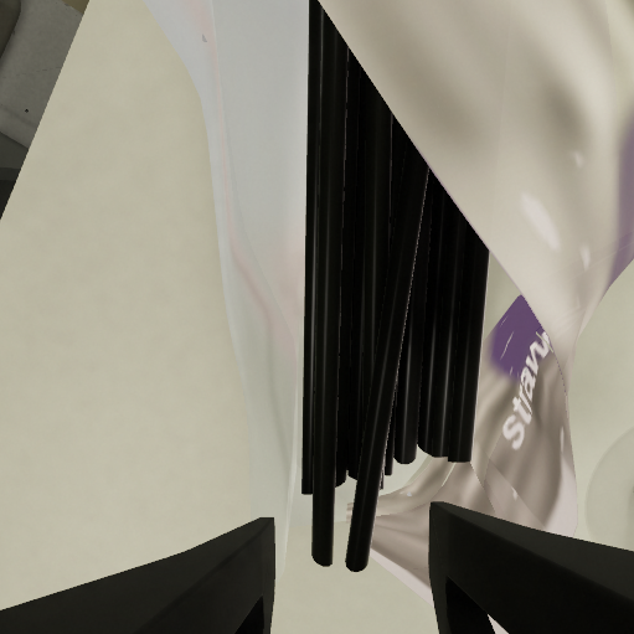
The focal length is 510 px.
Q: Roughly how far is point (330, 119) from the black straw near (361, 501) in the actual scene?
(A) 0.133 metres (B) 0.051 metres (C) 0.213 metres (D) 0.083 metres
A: (A) 0.133 metres
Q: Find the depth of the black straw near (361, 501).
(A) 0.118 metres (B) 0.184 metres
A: (B) 0.184 metres
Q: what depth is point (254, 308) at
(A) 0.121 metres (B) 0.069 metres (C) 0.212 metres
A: (C) 0.212 metres
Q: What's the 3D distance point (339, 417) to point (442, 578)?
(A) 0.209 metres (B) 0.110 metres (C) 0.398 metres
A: (B) 0.110 metres
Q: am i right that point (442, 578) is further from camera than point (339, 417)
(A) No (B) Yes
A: (A) No
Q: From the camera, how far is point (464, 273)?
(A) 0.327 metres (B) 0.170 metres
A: (B) 0.170 metres
